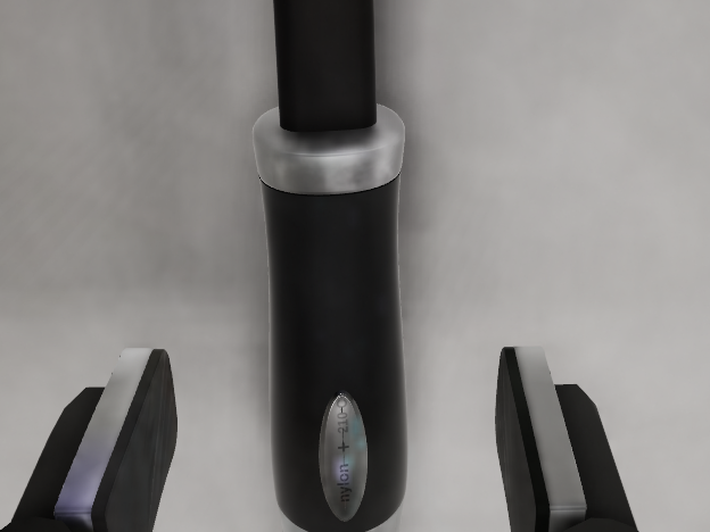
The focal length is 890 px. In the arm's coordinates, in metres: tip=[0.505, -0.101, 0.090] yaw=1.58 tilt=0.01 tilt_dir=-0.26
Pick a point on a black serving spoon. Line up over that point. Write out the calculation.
Black serving spoon: at (349, 456)
Spot straight below the gripper: (338, 343)
Offset right in the picture ≈ 0.001 m
Offset up in the picture ≈ -0.029 m
Picture right, in the arm's axes = (cos(yaw), sin(yaw)) = (cos(1.58), sin(1.58)) = (-0.009, 1.000)
Picture up, in the arm's axes = (-sin(yaw), cos(yaw)) = (-1.000, -0.009)
Move = offset right × picture right + offset up × picture up = 0.001 × (-0.009, 1.000) + (-0.029) × (-1.000, -0.009) = (0.029, 0.001) m
Target = tip + move = (0.505, -0.101) + (0.029, 0.001) = (0.534, -0.100) m
Length of the move = √(0.029² + 0.001²) = 0.029 m
Lined up already (within 0.02 m)? 0.029 ≥ 0.02, so no
